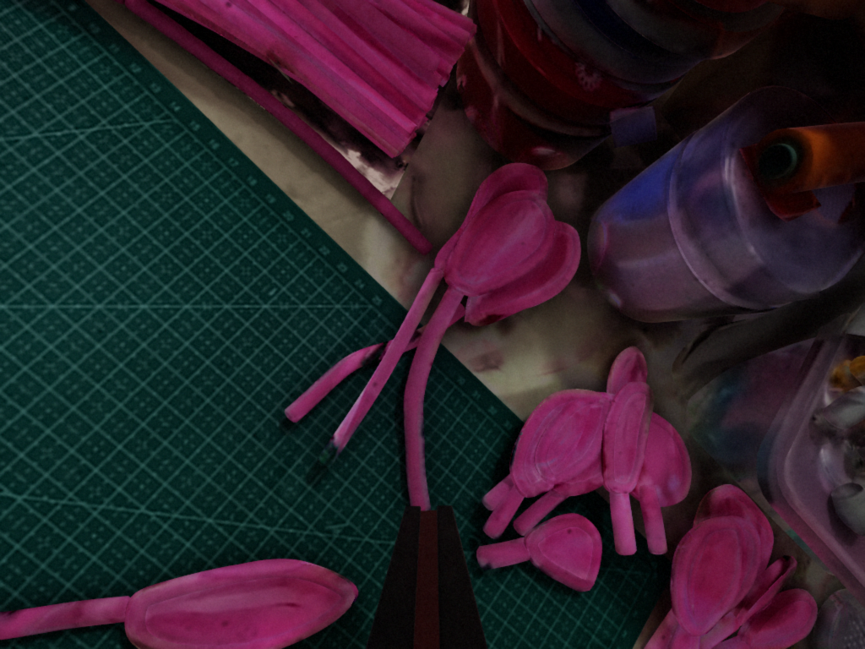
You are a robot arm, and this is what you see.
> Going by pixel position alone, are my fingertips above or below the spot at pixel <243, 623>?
above
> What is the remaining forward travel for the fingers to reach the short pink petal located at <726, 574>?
about 0.089 m
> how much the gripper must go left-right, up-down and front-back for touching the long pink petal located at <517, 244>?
0.039 m right, 0.095 m up, 0.090 m forward
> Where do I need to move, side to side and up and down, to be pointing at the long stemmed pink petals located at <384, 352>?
0.018 m left, 0.050 m up
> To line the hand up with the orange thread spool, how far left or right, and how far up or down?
0.142 m right, 0.124 m up
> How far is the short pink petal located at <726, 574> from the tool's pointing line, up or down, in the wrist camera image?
0.058 m down
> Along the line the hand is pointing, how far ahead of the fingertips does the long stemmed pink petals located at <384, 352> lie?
about 0.063 m
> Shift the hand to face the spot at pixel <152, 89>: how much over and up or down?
0.108 m left, 0.153 m up
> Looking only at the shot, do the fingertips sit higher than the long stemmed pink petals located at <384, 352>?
no
